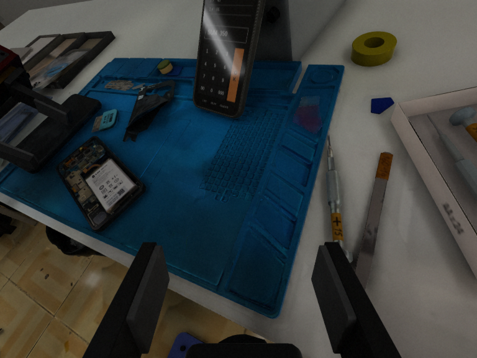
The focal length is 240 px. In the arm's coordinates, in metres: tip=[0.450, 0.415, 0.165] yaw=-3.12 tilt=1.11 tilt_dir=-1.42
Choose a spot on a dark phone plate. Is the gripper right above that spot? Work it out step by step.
Dark phone plate: pixel (144, 105)
Spot straight below the gripper: (264, 285)
Offset right in the picture ≈ -0.166 m
Offset up in the picture ≈ 0.252 m
Picture right, in the arm's axes = (cos(yaw), sin(yaw)) = (cos(-3.12), sin(-3.12)) = (-1.000, -0.022)
Picture up, in the arm's axes = (-sin(yaw), cos(yaw)) = (0.022, -1.000)
Move = offset right · picture right + offset up · picture up = -0.166 · (-1.000, -0.022) + 0.252 · (0.022, -1.000) = (0.172, -0.248) m
New position = tip + move = (0.450, 0.415) + (0.172, -0.248) = (0.622, 0.167) m
Distance to move = √(0.172² + (-0.248)²) = 0.302 m
Lined up (within 0.02 m)? 0.302 ≥ 0.02, so no
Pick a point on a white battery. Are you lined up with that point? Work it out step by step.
White battery: pixel (107, 184)
Spot straight below the gripper: (264, 285)
Offset right in the picture ≈ -0.177 m
Offset up in the picture ≈ 0.113 m
Picture right, in the arm's axes = (cos(yaw), sin(yaw)) = (cos(-3.12), sin(-3.12)) = (-1.000, -0.022)
Picture up, in the arm's axes = (-sin(yaw), cos(yaw)) = (0.022, -1.000)
Move = offset right · picture right + offset up · picture up = -0.177 · (-1.000, -0.022) + 0.113 · (0.022, -1.000) = (0.179, -0.109) m
New position = tip + move = (0.450, 0.415) + (0.179, -0.109) = (0.629, 0.306) m
Distance to move = √(0.179² + (-0.109)²) = 0.210 m
Lined up (within 0.02 m)? 0.210 ≥ 0.02, so no
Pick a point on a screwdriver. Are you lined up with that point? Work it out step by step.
Screwdriver: pixel (331, 178)
Spot straight below the gripper: (264, 285)
Offset right in the picture ≈ 0.067 m
Offset up in the picture ≈ 0.085 m
Picture right, in the arm's axes = (cos(yaw), sin(yaw)) = (cos(-3.12), sin(-3.12)) = (-1.000, -0.022)
Picture up, in the arm's axes = (-sin(yaw), cos(yaw)) = (0.022, -1.000)
Move = offset right · picture right + offset up · picture up = 0.067 · (-1.000, -0.022) + 0.085 · (0.022, -1.000) = (-0.065, -0.086) m
New position = tip + move = (0.450, 0.415) + (-0.065, -0.086) = (0.385, 0.329) m
Distance to move = √((-0.065)² + (-0.086)²) = 0.108 m
Lined up (within 0.02 m)? 0.108 ≥ 0.02, so no
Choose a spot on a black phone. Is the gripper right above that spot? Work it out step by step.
Black phone: pixel (224, 18)
Spot straight below the gripper: (264, 285)
Offset right in the picture ≈ -0.017 m
Offset up in the picture ≈ 0.264 m
Picture right, in the arm's axes = (cos(yaw), sin(yaw)) = (cos(-3.12), sin(-3.12)) = (-1.000, -0.022)
Picture up, in the arm's axes = (-sin(yaw), cos(yaw)) = (0.022, -1.000)
Move = offset right · picture right + offset up · picture up = -0.017 · (-1.000, -0.022) + 0.264 · (0.022, -1.000) = (0.023, -0.264) m
New position = tip + move = (0.450, 0.415) + (0.023, -0.264) = (0.473, 0.151) m
Distance to move = √(0.023² + (-0.264)²) = 0.265 m
Lined up (within 0.02 m)? 0.265 ≥ 0.02, so no
